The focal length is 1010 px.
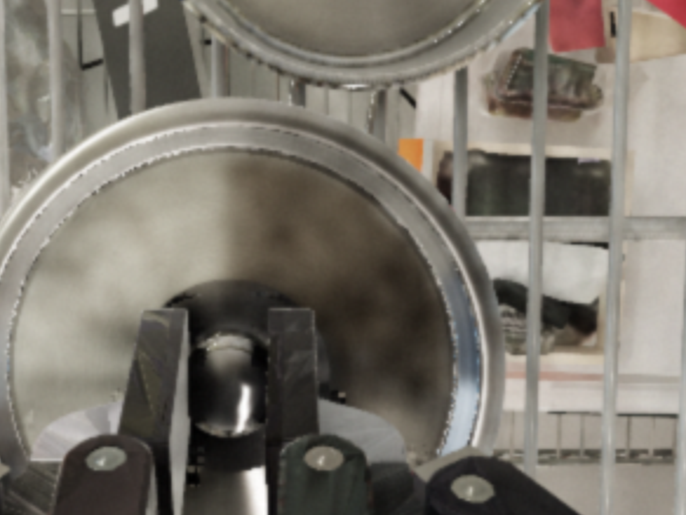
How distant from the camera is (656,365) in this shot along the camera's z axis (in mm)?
704

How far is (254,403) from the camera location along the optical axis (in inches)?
6.73

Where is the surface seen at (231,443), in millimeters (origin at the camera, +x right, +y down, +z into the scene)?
(-20, 33, 181)

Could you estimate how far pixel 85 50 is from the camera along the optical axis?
934 mm

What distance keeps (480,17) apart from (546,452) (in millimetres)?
719

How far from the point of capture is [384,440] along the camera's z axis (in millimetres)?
144

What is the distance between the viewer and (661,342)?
70.2 centimetres

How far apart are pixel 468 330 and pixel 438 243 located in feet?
0.055

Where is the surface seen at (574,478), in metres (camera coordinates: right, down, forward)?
(0.228, 0.219, 1.026)

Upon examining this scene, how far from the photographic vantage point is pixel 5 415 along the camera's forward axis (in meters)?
0.180

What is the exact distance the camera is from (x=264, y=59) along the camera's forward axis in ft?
0.717

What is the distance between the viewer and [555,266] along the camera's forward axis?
24.24 inches

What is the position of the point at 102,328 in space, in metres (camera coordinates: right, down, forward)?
(-0.043, 0.013, 0.178)

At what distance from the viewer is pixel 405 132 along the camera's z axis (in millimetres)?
968
